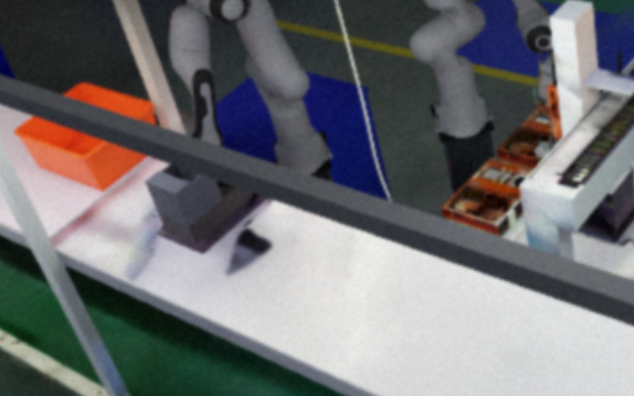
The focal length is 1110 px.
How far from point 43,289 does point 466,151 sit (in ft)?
4.43

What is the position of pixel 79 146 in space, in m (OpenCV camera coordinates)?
(-0.597, -0.130, 2.838)

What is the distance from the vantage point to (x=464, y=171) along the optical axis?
3.50m

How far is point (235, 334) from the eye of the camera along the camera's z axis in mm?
2181

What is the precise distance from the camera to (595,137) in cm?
270.2

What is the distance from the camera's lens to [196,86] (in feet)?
10.14

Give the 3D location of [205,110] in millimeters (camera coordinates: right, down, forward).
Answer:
(-310, -243, 3118)

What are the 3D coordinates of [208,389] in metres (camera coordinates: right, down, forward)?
(-0.277, 0.490, 2.841)

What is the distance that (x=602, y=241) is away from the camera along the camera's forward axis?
2964mm

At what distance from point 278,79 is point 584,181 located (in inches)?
40.31

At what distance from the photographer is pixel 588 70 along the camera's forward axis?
2.75 m

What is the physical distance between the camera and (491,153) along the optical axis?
3.47 metres

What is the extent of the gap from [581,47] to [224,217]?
0.97 metres

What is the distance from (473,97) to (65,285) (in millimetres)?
1419

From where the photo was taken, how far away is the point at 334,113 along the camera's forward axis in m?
3.73

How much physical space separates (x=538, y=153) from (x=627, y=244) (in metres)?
0.43

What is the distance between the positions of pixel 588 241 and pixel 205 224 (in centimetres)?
111.9

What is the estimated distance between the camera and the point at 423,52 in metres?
3.22
